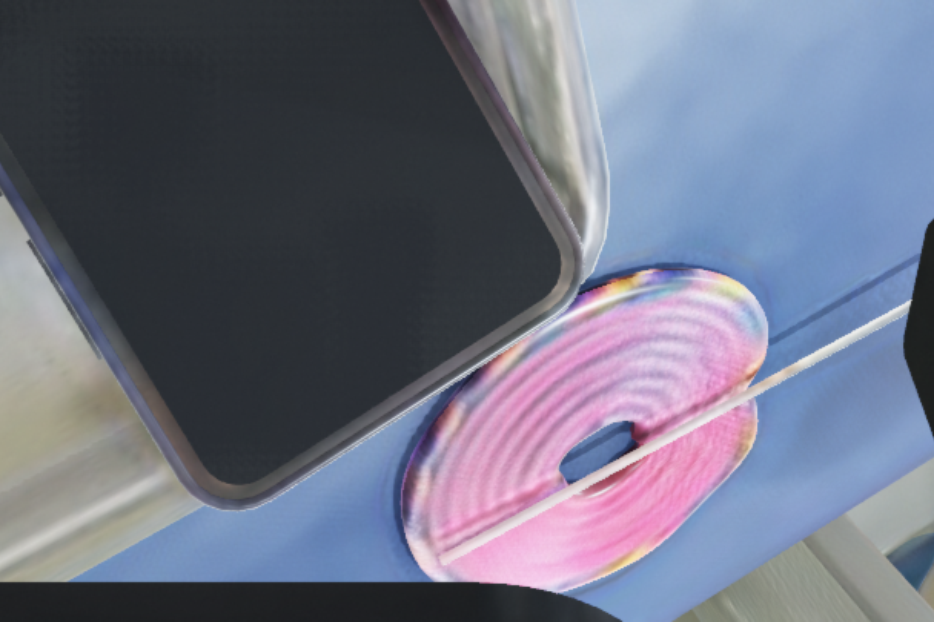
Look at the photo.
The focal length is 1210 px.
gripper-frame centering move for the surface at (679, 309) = Right by 0.091 meters, down by 0.148 meters.
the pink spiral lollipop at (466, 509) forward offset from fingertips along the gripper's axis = 0.226 meters.
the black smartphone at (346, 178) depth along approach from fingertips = 0.084 meters.
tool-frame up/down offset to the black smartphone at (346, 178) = Down by 0.028 meters.
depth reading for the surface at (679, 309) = 0.393 meters.
